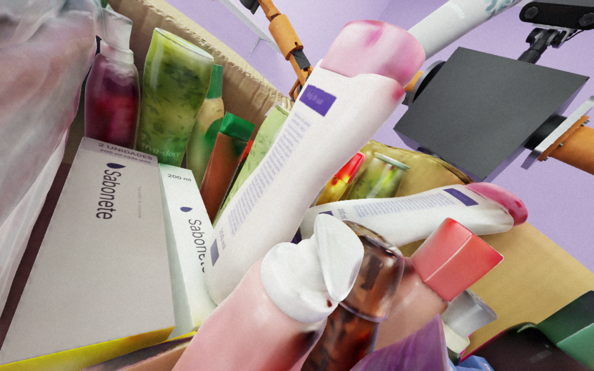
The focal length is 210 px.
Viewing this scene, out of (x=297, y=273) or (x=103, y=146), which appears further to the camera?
(x=103, y=146)

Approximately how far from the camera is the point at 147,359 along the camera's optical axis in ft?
0.34

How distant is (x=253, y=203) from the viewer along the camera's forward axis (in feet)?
0.42

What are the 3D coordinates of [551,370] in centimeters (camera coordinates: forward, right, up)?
(12.0, 14.2, -10.4)

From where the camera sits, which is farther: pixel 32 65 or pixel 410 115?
pixel 410 115

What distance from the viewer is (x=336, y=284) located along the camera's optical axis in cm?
4.3

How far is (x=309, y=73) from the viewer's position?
60.5cm

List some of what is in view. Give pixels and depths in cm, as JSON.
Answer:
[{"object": "green bottle", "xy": [170, 123], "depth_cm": 21.7}, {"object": "red bottle", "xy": [111, 124], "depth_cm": 20.1}, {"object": "white bottle", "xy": [281, 200], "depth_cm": 11.7}, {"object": "green tipped tube", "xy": [232, 139], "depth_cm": 24.7}]

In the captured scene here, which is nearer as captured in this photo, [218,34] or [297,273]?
[297,273]

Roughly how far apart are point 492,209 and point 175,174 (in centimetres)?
30.3

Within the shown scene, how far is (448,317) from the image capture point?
13.3 centimetres

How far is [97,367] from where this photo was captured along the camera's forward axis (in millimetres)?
92

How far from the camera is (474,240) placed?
0.11 metres

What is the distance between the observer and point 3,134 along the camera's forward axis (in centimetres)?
6.9

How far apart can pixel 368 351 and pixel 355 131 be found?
9.0 centimetres

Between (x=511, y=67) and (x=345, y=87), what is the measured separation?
69.4cm

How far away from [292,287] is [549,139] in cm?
69.5

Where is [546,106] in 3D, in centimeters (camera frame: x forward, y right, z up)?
(47.1, 54.8, 17.4)
